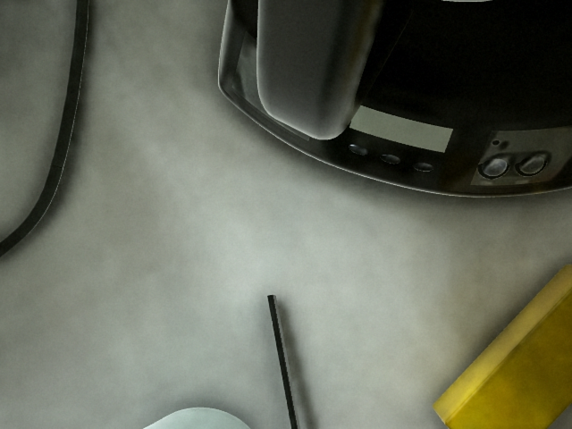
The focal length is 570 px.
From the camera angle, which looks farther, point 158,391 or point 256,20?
point 158,391

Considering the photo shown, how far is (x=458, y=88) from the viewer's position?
0.202 meters

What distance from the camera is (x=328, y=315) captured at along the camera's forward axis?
24.4 cm

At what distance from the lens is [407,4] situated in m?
0.182

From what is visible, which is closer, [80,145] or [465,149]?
[465,149]

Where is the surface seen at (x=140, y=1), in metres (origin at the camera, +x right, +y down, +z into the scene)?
(-0.066, -0.097, 0.262)

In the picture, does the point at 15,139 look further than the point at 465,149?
Yes

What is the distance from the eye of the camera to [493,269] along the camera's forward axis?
0.241 meters

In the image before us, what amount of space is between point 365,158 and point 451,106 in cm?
3.9

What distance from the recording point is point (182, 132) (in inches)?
10.05

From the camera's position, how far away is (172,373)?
24.7 cm

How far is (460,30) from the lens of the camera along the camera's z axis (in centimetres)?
20.9

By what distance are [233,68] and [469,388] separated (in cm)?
15.4

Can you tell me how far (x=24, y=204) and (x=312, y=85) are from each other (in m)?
0.180

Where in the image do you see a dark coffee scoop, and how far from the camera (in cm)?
(283, 355), 23.3 cm

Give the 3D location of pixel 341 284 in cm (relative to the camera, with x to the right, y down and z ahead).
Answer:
(2.4, 3.0, 24.5)

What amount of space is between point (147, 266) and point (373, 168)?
0.349 feet

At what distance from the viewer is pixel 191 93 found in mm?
256
